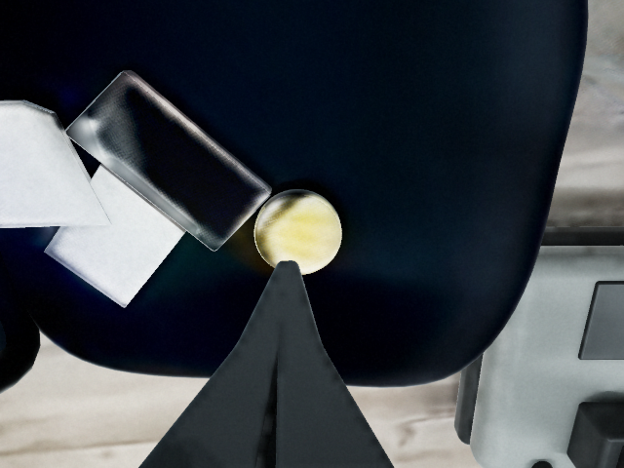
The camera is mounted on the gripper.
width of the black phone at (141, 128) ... 8.0 centimetres.
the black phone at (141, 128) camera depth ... 37.8 centimetres.
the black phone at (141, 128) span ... 15.9 centimetres.
